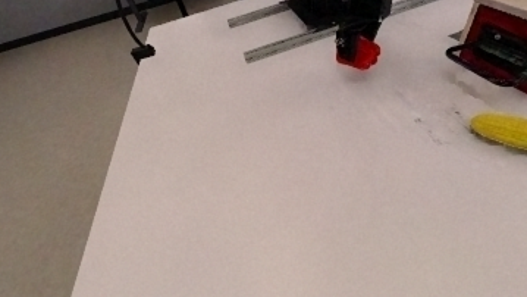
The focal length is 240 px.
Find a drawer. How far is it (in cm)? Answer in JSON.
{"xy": [502, 56], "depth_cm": 33.8}
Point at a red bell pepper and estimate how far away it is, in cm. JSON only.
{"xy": [366, 49], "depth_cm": 35.8}
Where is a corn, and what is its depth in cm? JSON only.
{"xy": [508, 125], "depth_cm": 27.6}
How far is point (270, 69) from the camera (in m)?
0.502
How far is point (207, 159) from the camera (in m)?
0.367
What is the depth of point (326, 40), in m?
0.541
